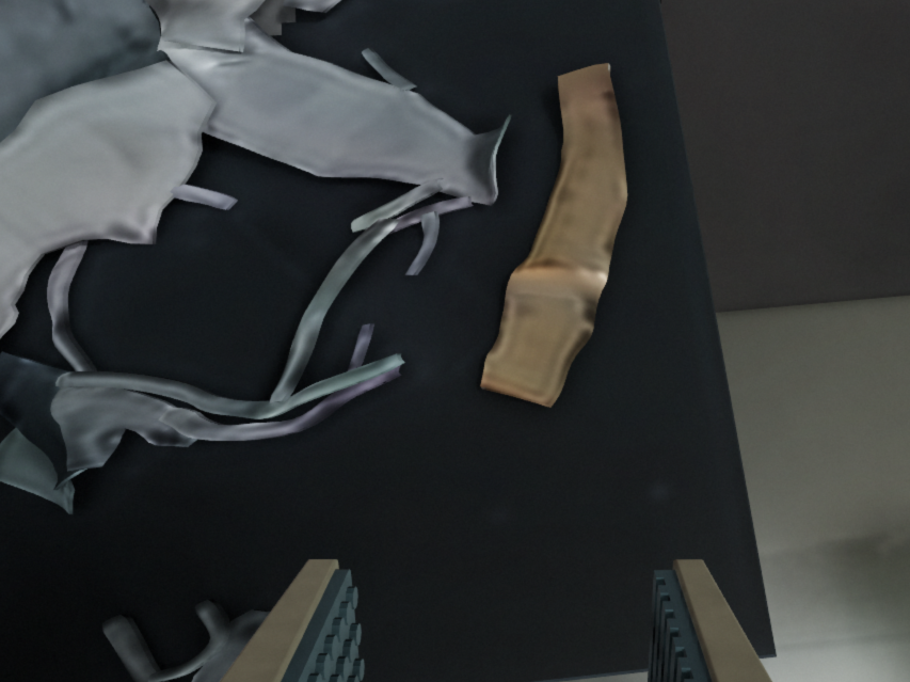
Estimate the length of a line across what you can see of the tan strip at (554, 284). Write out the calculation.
Physical size ≈ 13.4 cm
Opposite edges: (525, 400), (610, 71)
Size in pixels = √((610 − 525)² + (400 − 71)²) = 340 px
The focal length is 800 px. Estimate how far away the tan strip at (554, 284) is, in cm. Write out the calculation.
Depth = focal length × physical size ÷ size in pixels = 800 × 13.4 ÷ 340 = 31.5 cm
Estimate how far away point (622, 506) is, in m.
0.284
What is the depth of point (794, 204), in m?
0.877
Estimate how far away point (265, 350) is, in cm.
29.9
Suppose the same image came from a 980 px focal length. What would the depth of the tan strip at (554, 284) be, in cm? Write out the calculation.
Depth = focal length × physical size ÷ size in pixels = 980 × 13.4 ÷ 340 = 38.6 cm
